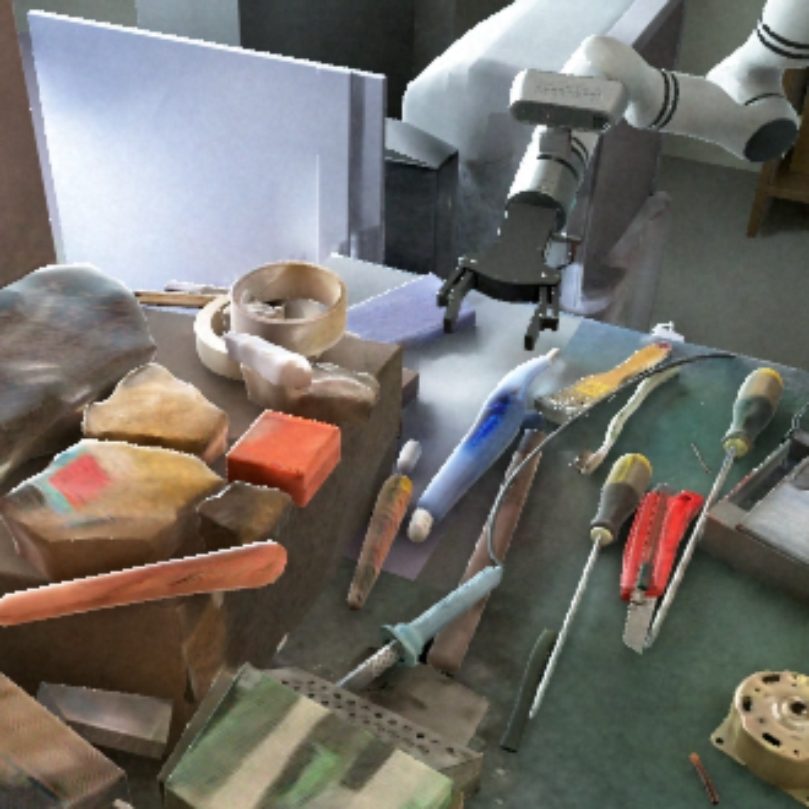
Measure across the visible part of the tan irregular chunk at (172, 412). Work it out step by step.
Actual size ≈ 8.7 cm
Edges: (108, 398), (227, 425)
Size in the image = √((227 − 108)² + (425 − 398)²) = 122 px
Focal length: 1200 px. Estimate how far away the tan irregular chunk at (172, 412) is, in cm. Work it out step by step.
Distance from the camera = focal length × actual size / size in the image = 1200 × 8.7 / 122 = 85.6 cm
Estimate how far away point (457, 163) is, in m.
1.941
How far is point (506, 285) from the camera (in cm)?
100.5
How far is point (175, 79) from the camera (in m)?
1.805
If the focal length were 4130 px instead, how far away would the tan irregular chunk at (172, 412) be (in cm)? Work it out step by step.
Distance from the camera = focal length × actual size / size in the image = 4130 × 8.7 / 122 = 294.5 cm
